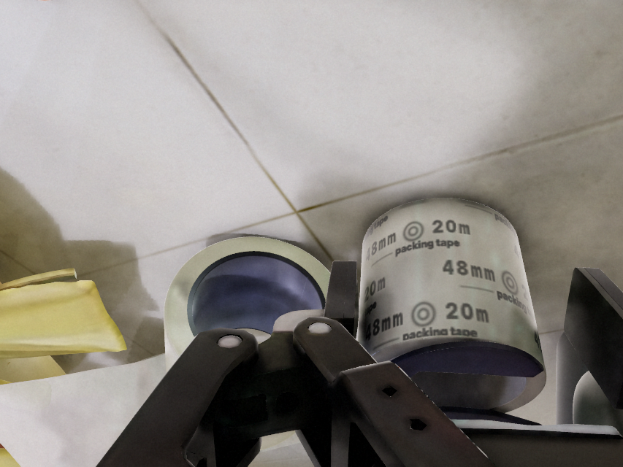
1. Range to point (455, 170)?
About 164 millimeters.
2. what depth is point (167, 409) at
About 96 millimeters.
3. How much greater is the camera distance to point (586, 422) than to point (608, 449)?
About 60 millimeters.
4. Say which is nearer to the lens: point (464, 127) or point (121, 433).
Point (121, 433).
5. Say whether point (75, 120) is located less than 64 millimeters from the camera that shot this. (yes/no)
No.
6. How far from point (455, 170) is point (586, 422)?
About 79 millimeters.
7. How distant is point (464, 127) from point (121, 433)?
About 112 millimeters.
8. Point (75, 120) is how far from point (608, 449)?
About 150 millimeters.
